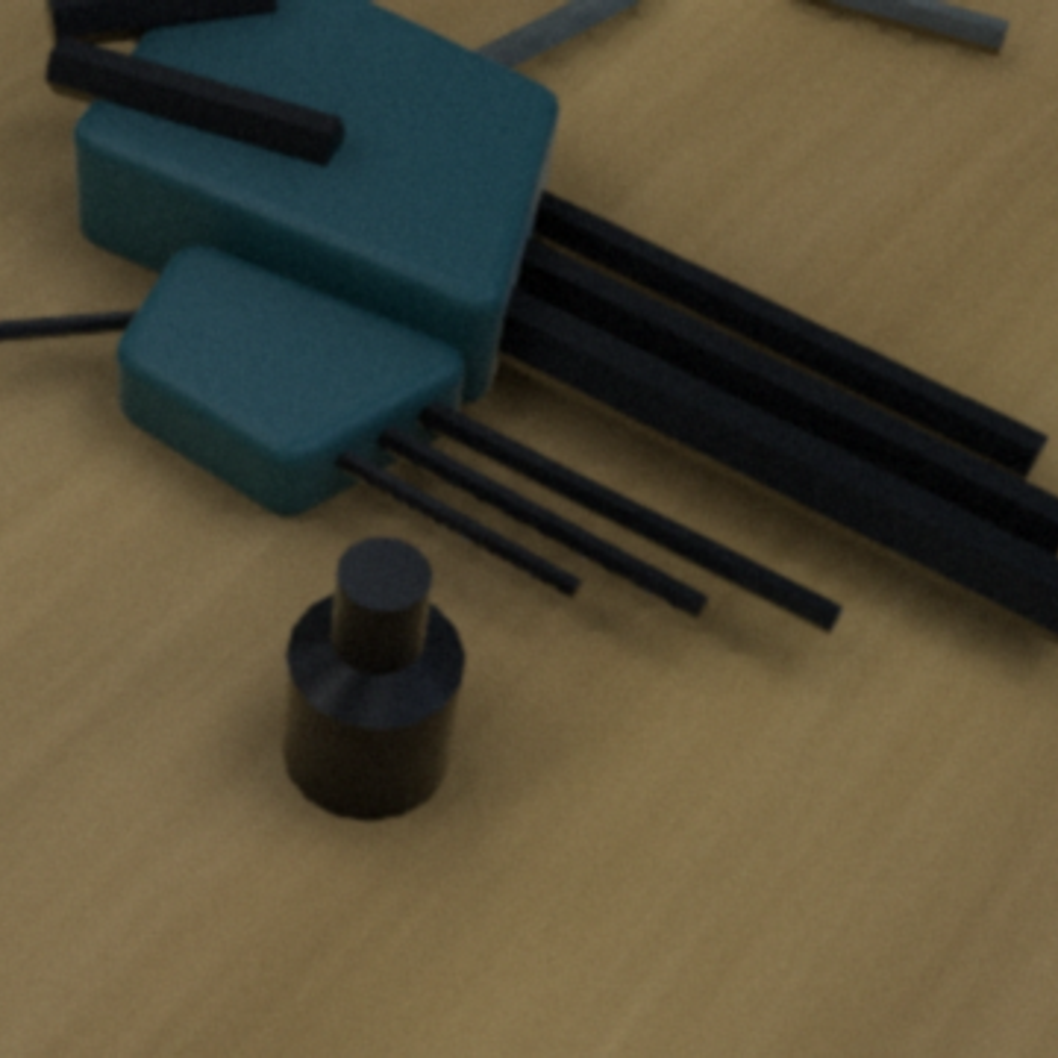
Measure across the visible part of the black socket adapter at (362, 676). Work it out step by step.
True span ≈ 1.9 cm
Edges: (285, 664), (461, 692)
Span in the image = sqrt((461 - 285)^2 + (692 - 664)^2) = 178 px
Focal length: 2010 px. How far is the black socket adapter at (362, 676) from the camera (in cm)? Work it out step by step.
Depth = focal length * true span / span in the image = 2010 * 1.9 / 178 = 21.5 cm
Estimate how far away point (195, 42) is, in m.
0.283
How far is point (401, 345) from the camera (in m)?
0.257
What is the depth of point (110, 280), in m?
0.280
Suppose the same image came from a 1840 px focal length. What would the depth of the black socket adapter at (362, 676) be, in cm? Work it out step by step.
Depth = focal length * true span / span in the image = 1840 * 1.9 / 178 = 19.6 cm
